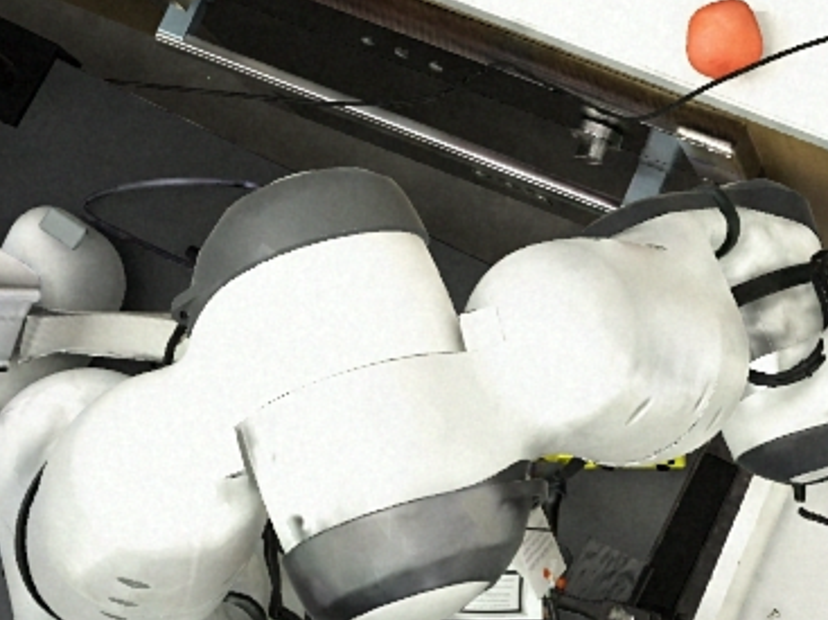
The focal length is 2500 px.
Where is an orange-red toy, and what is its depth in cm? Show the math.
Position in the image: (736, 34)
Opposite edges: (686, 52), (757, 21)
Size in the image = sqrt((757 - 686)**2 + (52 - 21)**2) = 77 px
Actual size ~ 5.2 cm
Distance = focal length * actual size / size in the image = 2500 * 5.2 / 77 = 168.8 cm
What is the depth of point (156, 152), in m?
1.888
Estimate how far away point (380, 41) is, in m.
1.953
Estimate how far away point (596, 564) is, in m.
1.754
